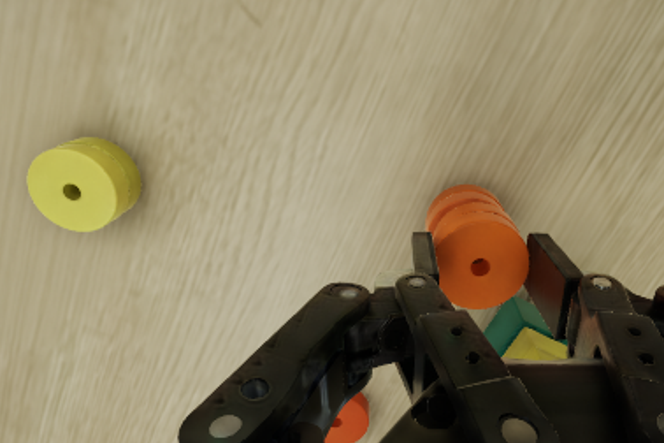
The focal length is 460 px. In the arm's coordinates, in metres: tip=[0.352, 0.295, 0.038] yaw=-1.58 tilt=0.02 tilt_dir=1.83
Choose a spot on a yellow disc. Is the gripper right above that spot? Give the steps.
Yellow disc: pixel (71, 181)
Going straight down, the gripper lands at: (471, 242)
Error right in the picture ≈ -0.161 m
Error up in the picture ≈ 0.020 m
Picture right, in the arm's axes = (cos(yaw), sin(yaw)) = (cos(-1.58), sin(-1.58)) = (-0.009, -1.000)
Picture up, in the arm's axes = (-sin(yaw), cos(yaw)) = (1.000, -0.009)
Move = error right × picture right + error up × picture up = -0.161 × (-0.009, -1.000) + 0.020 × (1.000, -0.009) = (0.021, 0.161) m
New position = tip + move = (0.352, 0.295) + (0.021, 0.161) = (0.373, 0.456) m
Length of the move = √(0.021² + 0.161²) = 0.162 m
Lined up (within 0.02 m)? 0.162 ≥ 0.02, so no
